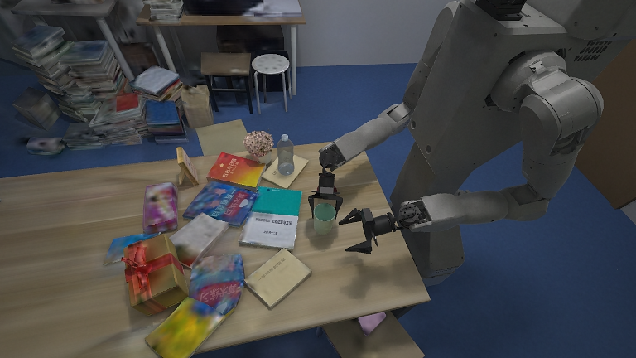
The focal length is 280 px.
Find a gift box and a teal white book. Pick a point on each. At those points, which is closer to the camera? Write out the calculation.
Gift box: pixel (146, 277), depth ≈ 82.9 cm
Teal white book: pixel (269, 201), depth ≈ 115.8 cm
Comparison: 82.9 < 115.8
Closer: gift box
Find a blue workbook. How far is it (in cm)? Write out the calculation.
Location: (223, 202)
Edge pixels: (194, 198), (249, 211)
Apparent size = sqrt((249 - 194)^2 + (211 - 198)^2) = 57 px
Real size ≈ 23.3 cm
Depth = focal length * real size / apparent size = 280 * 23.3 / 57 = 114.5 cm
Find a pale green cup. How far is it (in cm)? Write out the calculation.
Location: (321, 226)
Edge pixels: (324, 203), (324, 234)
Apparent size = 234 - 203 = 31 px
Real size ≈ 11.9 cm
Depth = focal length * real size / apparent size = 280 * 11.9 / 31 = 107.5 cm
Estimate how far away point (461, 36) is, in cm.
69.8
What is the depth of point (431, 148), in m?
0.880
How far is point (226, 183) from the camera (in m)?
1.213
